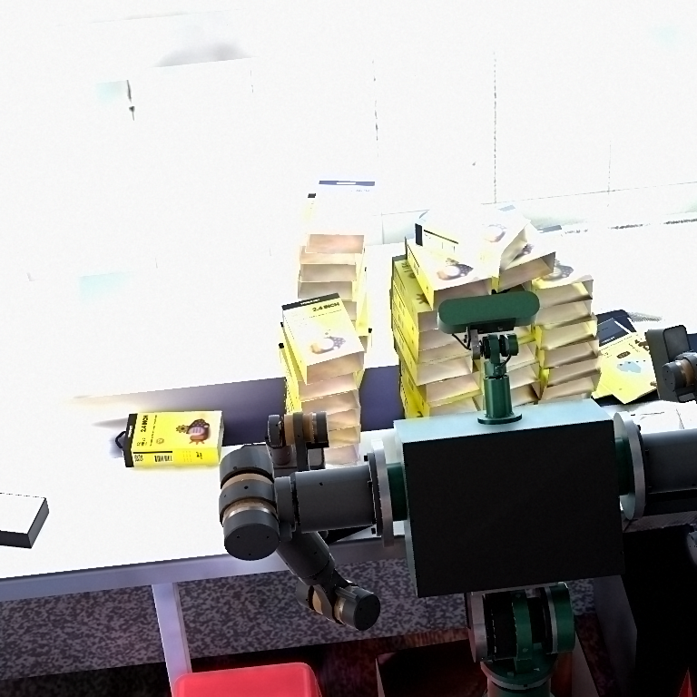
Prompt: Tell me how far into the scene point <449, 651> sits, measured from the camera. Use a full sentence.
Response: From the viewpoint of this photo, point <449, 651> is 3.56 meters away.

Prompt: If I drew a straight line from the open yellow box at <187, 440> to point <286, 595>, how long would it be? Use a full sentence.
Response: The real-world distance between the open yellow box at <187, 440> and point <286, 595> is approximately 0.85 meters.

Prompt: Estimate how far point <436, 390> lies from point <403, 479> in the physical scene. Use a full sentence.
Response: The 3D distance between point <403, 479> and point <436, 390> comes to 0.65 meters.

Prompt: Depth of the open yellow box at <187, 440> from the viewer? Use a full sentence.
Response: In camera coordinates, the open yellow box at <187, 440> has a depth of 3.38 meters.

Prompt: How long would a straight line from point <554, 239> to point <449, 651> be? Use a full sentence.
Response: The distance from point <554, 239> to point <449, 651> is 0.87 meters.

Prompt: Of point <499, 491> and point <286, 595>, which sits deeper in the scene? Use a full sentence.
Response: In terms of distance to the camera, between point <499, 491> and point <286, 595> the larger belongs to point <286, 595>.

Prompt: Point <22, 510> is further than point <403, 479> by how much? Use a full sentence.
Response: Along the optical axis, point <22, 510> is offset behind point <403, 479> by 0.59 meters.

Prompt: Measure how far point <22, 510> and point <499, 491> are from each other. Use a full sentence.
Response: As the crow flies, point <22, 510> to point <499, 491> is 1.04 meters.

